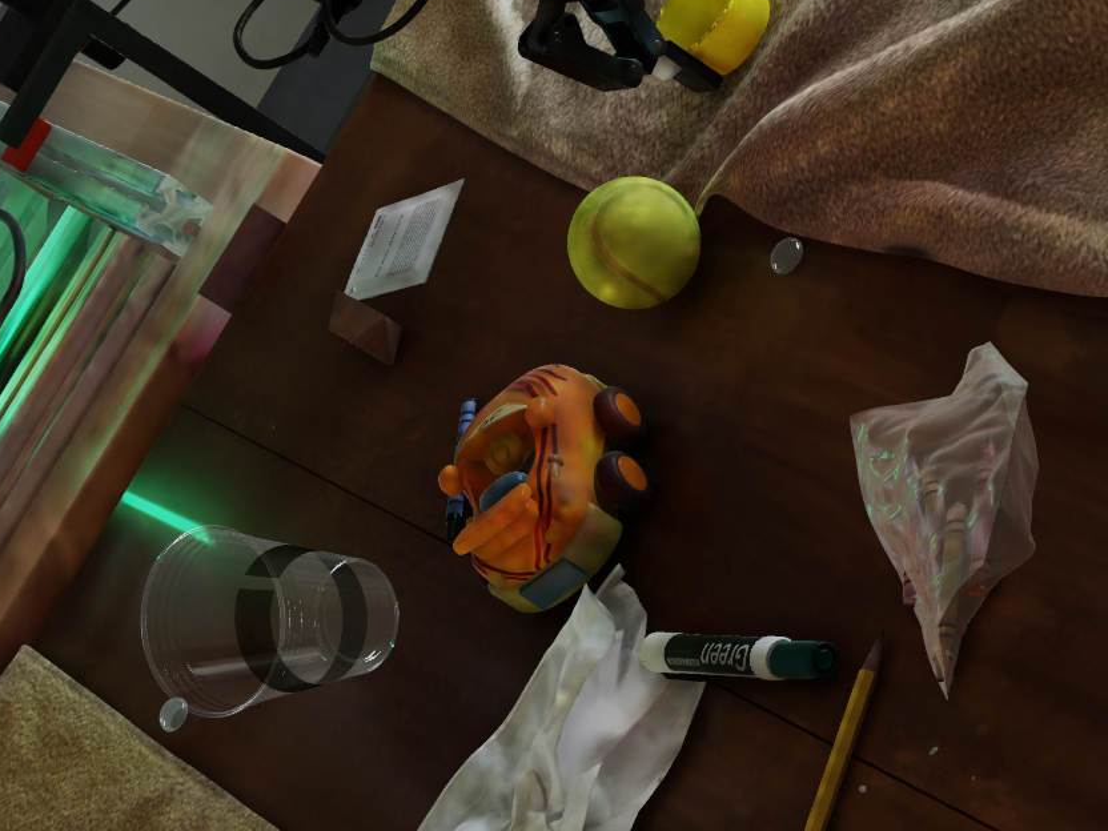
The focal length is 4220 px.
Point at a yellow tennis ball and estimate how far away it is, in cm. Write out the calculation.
Position in the image: (646, 257)
Opposite edges: (574, 272), (693, 213)
Apparent size = sqrt((693 - 574)^2 + (272 - 213)^2) = 133 px
True size: about 6.4 cm
Distance = focal length * true size / apparent size = 4220 * 6.4 / 133 = 203.1 cm
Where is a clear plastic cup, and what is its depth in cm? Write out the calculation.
Position in the image: (325, 601)
Opposite edges: (141, 604), (383, 661)
Apparent size = sqrt((383 - 141)^2 + (661 - 604)^2) = 249 px
True size: about 13.0 cm
Distance = focal length * true size / apparent size = 4220 * 13.0 / 249 = 220.3 cm
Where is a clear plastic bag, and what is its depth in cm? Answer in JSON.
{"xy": [927, 505], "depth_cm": 172.8}
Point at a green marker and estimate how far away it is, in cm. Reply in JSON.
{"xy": [739, 659], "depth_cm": 182.4}
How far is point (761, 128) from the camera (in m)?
1.989
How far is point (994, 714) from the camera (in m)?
1.695
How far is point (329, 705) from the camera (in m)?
2.114
